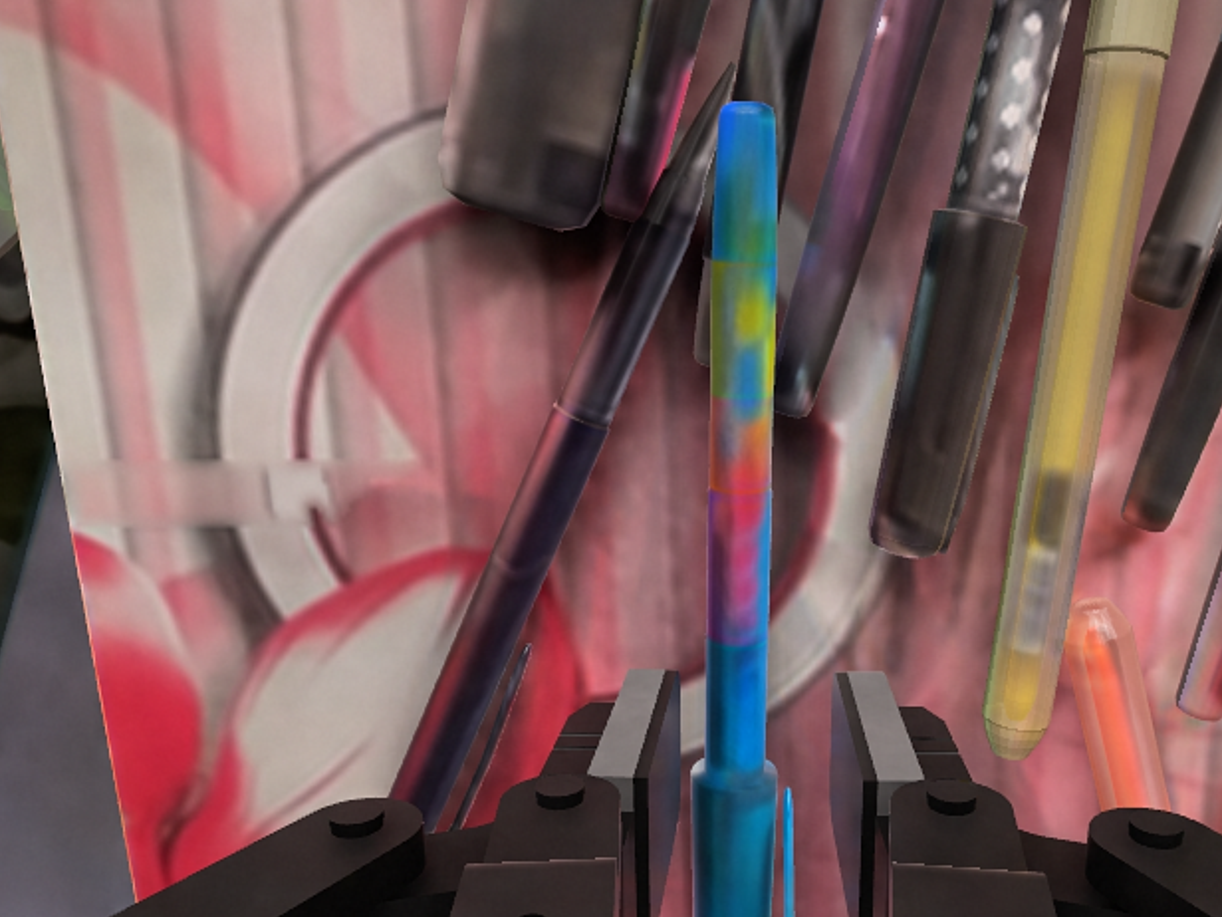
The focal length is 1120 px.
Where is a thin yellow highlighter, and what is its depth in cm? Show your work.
Position in the image: (1032, 562)
Edges: (1001, 755), (1128, 44)
Size in the image = √((1128 − 1001)² + (755 − 44)²) = 722 px
Actual size ≈ 9.9 cm
Distance = focal length × actual size ÷ size in the image = 1120 × 9.9 ÷ 722 = 15.4 cm
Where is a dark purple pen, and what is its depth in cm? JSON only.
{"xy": [611, 362], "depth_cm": 15.6}
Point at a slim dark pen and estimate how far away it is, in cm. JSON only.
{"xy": [869, 159], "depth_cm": 14.9}
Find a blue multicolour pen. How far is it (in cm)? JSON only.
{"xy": [744, 773], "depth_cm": 16.7}
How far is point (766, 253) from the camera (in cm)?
14.5
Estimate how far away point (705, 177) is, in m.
0.153
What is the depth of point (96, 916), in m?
0.386
